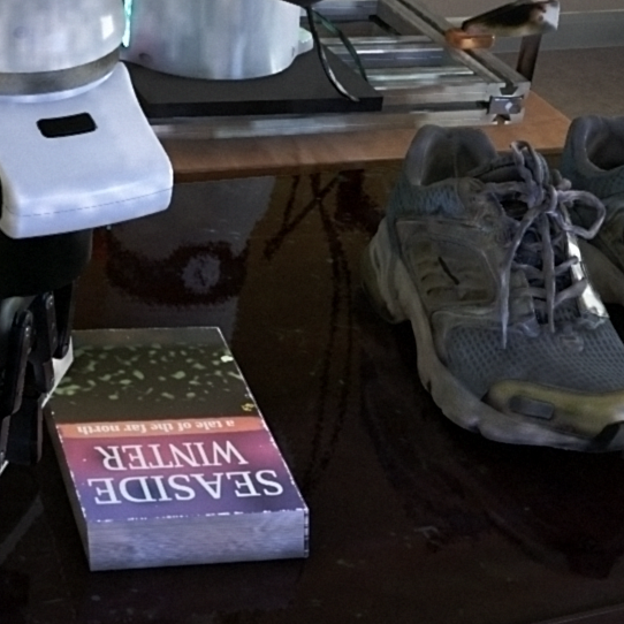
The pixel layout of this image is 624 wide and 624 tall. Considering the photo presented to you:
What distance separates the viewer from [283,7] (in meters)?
1.28

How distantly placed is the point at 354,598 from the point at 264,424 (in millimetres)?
108

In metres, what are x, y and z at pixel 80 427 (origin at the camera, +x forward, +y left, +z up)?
(0.813, 0.112, -0.056)

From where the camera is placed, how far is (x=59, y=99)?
609mm

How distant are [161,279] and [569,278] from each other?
0.25 meters

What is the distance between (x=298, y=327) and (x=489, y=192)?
0.469 ft

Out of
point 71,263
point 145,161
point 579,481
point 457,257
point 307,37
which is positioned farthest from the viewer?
point 307,37

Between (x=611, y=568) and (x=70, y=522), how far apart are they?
26.2cm

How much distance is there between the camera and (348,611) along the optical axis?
76.5 cm

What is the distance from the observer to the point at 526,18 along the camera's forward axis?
143.6 centimetres

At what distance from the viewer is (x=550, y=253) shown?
0.93 meters

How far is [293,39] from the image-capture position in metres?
1.31

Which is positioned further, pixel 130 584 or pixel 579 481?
pixel 579 481

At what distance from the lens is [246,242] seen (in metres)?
1.09

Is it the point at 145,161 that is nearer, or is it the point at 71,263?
the point at 145,161

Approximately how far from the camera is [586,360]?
89.2 cm

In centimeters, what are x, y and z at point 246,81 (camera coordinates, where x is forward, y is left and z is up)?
(126.6, 4.9, 17.4)
